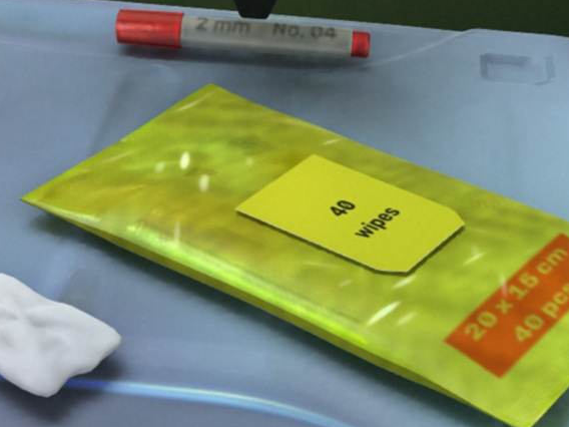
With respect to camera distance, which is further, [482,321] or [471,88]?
[471,88]

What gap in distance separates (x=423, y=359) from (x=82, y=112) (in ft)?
0.890

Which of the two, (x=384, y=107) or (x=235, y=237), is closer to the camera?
(x=235, y=237)

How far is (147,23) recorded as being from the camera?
35.40 inches

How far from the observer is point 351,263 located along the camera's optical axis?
2.306ft

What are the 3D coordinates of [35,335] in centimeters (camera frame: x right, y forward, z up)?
(-9.9, 65.7, -4.8)

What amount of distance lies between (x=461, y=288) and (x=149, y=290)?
0.443ft

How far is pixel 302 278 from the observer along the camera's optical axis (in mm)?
694

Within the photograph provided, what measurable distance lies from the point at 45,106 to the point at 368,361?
259 mm

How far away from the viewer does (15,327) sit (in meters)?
0.661

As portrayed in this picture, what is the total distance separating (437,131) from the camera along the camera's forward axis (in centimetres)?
84.7

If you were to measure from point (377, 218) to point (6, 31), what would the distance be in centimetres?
29.7

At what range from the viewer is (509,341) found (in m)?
0.671

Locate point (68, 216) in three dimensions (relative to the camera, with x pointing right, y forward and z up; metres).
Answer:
(-0.097, 0.740, -0.001)

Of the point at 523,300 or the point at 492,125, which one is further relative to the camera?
the point at 492,125

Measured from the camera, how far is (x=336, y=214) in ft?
2.398

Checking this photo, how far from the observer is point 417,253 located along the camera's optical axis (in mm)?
708
